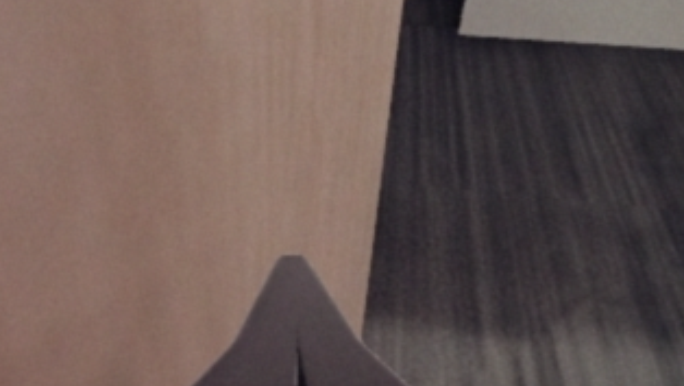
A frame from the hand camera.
Measured from the camera, the closer of the surface at (42, 358) and the surface at (251, 35) is the surface at (42, 358).
Measured from the camera, the closer of the surface at (484, 38) and the surface at (397, 352) is the surface at (397, 352).
Measured from the camera, the closer of the surface at (282, 158) and the surface at (543, 206) is the surface at (282, 158).
The camera is separated from the surface at (491, 371) by 30.4 in.
Taking depth into account, the surface at (251, 35) and the surface at (282, 158) are 2.2 in apart.
